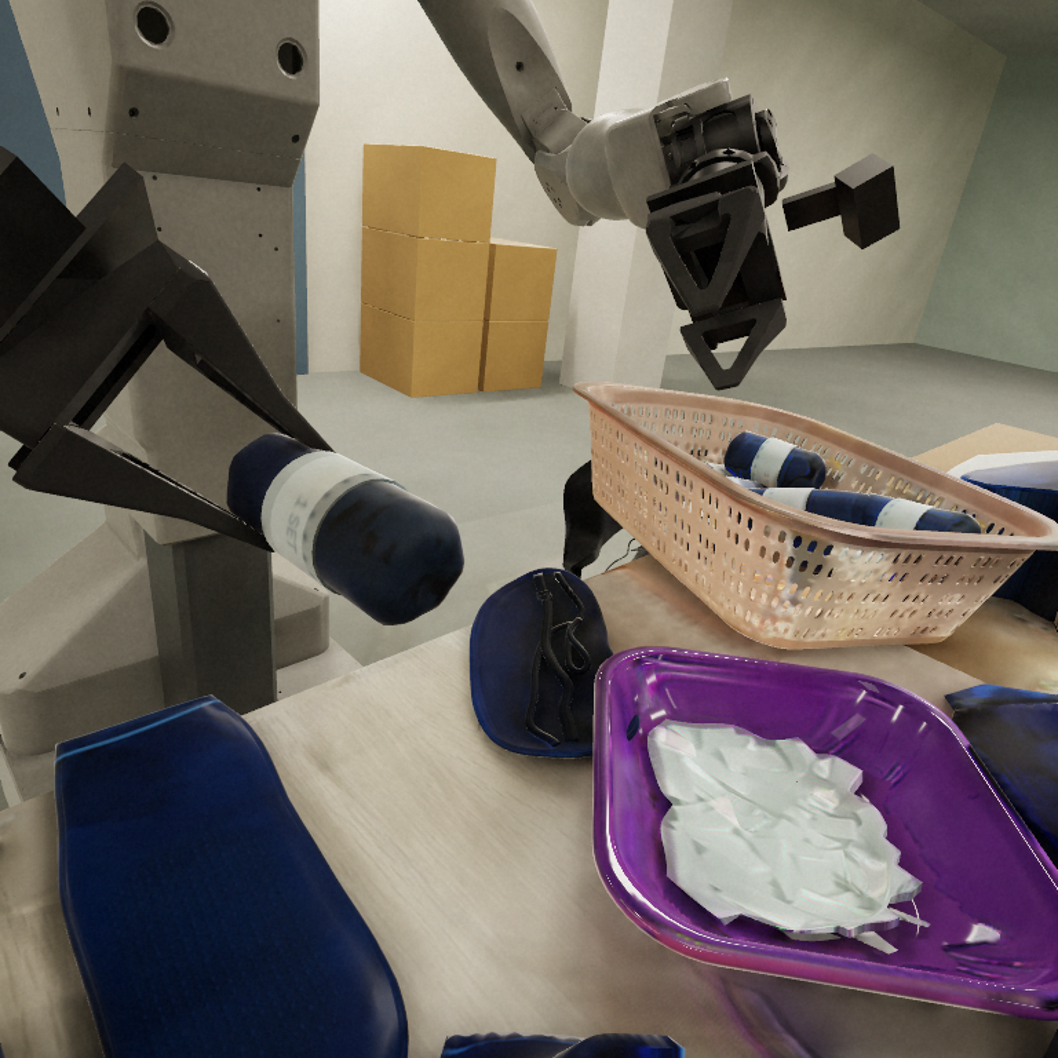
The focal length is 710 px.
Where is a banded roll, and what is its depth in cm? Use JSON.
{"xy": [379, 555], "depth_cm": 20.1}
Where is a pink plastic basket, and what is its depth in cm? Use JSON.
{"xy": [776, 595], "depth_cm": 46.0}
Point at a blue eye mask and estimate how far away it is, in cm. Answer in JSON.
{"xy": [557, 628], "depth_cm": 46.0}
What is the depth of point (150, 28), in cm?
64.0
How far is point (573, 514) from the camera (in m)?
1.206
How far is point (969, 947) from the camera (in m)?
0.285
